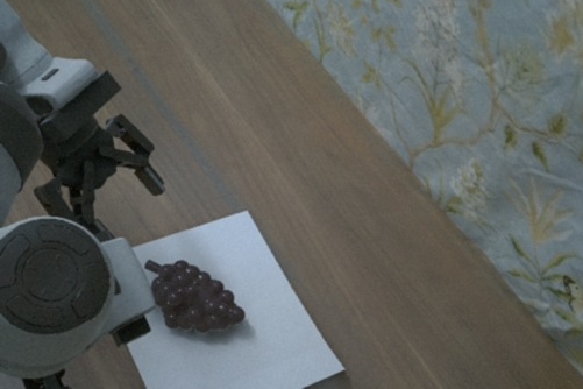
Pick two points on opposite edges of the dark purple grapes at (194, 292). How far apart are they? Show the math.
True span ≈ 7.7 cm
Edge pixels: (194, 265), (194, 329)
Span in the image = 329 - 265 = 64 px
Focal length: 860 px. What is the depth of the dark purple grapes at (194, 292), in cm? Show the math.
Distance from the camera = focal length · true span / span in the image = 860 · 7.7 / 64 = 103.5 cm
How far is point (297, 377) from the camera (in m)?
1.03
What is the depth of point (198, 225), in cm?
116.9
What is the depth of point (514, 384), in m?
1.09
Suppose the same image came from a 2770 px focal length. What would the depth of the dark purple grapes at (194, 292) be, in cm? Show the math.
Distance from the camera = focal length · true span / span in the image = 2770 · 7.7 / 64 = 333.3 cm
